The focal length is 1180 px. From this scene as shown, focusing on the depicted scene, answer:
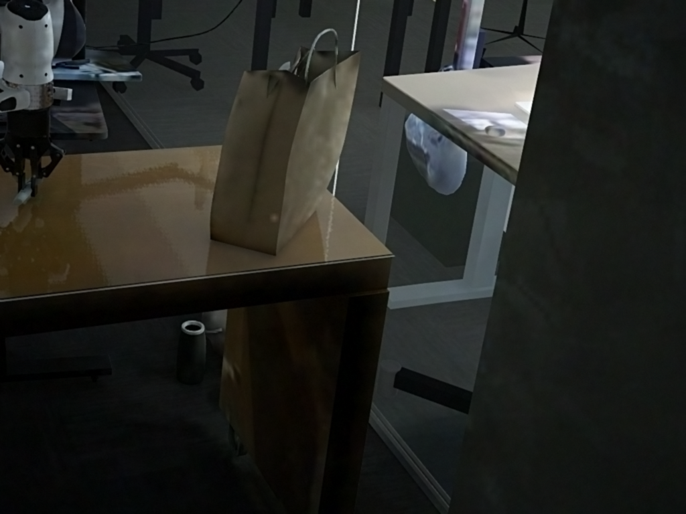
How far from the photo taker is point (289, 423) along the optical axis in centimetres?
249.2

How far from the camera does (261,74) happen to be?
2.005 meters

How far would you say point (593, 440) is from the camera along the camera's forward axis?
2087 millimetres

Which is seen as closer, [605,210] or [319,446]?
[605,210]

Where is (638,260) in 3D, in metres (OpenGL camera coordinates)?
(0.484, -0.006, -1.930)

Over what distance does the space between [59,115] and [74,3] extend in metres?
0.372

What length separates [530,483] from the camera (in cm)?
227.7

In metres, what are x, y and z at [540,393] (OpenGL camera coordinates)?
(0.372, -0.258, -2.218)

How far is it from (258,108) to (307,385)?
2.097 ft

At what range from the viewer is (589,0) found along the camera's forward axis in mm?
1972

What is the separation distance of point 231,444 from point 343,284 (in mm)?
905

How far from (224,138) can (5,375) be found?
129.5 centimetres

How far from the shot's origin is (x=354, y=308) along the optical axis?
2194 mm

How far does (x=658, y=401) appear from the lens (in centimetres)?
191.9

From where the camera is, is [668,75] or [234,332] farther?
[234,332]

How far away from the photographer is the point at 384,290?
2211mm

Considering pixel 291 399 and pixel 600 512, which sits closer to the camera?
pixel 600 512

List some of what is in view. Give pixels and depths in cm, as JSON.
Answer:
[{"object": "dark flask", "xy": [186, 365], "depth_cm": 313.5}, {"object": "brown paper bag", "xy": [313, 102], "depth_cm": 202.0}]
